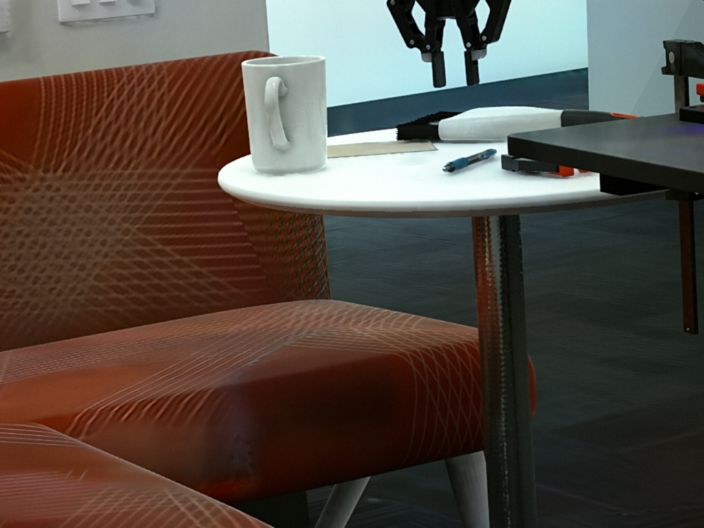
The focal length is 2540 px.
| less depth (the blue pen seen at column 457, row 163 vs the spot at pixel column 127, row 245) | blue pen seen at column 457, row 163 |
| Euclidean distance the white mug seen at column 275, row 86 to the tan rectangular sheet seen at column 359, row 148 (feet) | 0.8 |
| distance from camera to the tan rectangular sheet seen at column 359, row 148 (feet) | 9.6 |
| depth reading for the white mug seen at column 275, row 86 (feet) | 8.9 |
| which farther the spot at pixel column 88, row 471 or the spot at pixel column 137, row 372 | spot at pixel column 137, row 372 |
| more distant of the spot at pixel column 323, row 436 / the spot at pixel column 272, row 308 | spot at pixel column 272, row 308 |
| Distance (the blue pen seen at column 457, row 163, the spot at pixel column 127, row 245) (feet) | 2.9 |
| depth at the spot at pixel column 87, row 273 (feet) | 11.3 |
